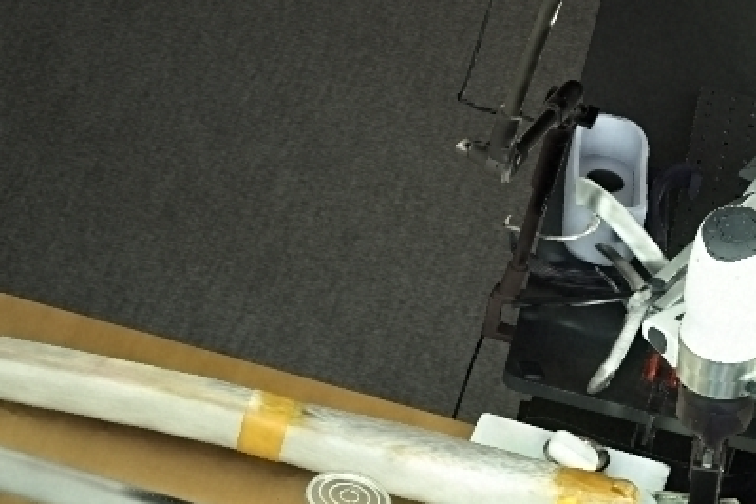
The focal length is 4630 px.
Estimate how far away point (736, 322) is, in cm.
441.5
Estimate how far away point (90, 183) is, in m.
6.209
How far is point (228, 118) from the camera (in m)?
6.420
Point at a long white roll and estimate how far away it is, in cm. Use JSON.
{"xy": [116, 387], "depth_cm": 450.6}
